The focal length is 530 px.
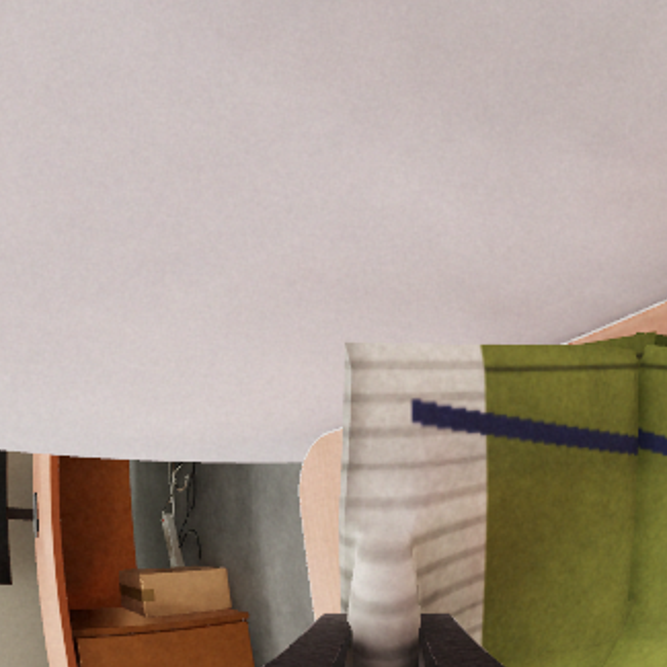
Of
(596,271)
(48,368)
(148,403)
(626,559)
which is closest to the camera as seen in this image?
(626,559)

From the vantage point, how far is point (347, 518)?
9.9 cm

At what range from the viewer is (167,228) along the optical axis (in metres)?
0.119

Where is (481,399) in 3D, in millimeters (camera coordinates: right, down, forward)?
(33, 15, 117)

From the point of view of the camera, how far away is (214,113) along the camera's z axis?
0.283ft

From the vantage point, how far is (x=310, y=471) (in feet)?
1.240

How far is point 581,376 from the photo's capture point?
12.5 cm

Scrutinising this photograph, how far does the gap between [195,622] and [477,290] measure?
1.958 m

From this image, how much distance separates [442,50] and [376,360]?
0.212ft

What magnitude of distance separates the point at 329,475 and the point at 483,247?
253 mm

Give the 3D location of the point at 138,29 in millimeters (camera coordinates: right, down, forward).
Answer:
(-30, -44, 67)

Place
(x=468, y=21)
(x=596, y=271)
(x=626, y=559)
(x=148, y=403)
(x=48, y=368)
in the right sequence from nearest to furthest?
(x=468, y=21)
(x=626, y=559)
(x=596, y=271)
(x=48, y=368)
(x=148, y=403)

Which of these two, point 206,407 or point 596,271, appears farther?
point 206,407

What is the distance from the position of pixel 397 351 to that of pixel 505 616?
0.234ft

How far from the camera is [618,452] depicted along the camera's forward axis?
12.5 centimetres

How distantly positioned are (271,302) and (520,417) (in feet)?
0.270

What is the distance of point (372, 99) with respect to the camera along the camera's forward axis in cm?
8.7

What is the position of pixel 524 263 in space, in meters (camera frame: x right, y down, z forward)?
(0.058, -0.021, 0.155)

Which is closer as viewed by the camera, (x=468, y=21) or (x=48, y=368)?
(x=468, y=21)

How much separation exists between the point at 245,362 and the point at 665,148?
0.169 m

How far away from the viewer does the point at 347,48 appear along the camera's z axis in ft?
0.247

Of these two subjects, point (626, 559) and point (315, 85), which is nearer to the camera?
point (315, 85)

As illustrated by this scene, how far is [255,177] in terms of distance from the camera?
0.105 m
